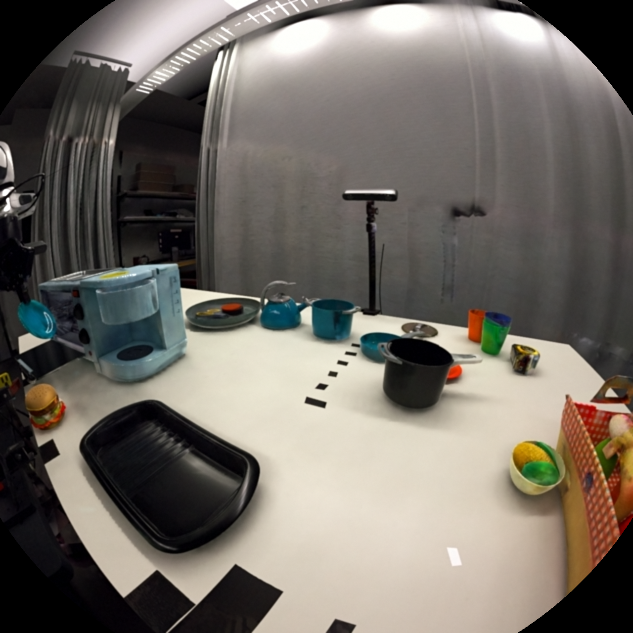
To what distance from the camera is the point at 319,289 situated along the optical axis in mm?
1247

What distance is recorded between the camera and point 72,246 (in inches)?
52.96

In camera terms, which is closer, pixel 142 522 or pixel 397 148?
pixel 142 522

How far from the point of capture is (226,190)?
1.323 metres

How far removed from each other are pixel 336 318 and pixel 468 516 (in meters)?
0.501

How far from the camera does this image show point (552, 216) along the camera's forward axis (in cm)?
69.5

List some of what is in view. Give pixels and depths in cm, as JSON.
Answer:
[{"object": "small rounded block", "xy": [519, 355], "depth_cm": 45.1}, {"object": "black pot", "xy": [421, 378], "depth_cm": 35.1}, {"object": "shiny teal disc", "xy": [41, 321], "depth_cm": 30.1}, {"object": "black baking tray", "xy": [143, 476], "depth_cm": 22.0}, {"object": "teal pot", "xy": [326, 325], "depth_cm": 63.2}, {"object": "light blue breakfast machine", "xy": [105, 306], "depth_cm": 31.8}]

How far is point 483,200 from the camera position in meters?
0.823

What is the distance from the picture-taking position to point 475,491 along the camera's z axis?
212 mm

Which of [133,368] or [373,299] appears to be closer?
[133,368]

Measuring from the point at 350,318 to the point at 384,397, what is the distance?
27.2 cm

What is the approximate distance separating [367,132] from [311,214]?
18.80 inches

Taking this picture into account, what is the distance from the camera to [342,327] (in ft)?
2.094

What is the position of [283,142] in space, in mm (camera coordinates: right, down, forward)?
(-170, -886, 1105)

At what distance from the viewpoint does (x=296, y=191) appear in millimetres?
1160

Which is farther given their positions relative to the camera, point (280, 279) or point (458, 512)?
point (280, 279)

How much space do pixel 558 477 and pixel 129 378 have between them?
689 mm

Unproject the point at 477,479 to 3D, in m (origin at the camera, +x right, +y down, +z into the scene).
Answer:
(0.197, 0.199, 0.228)
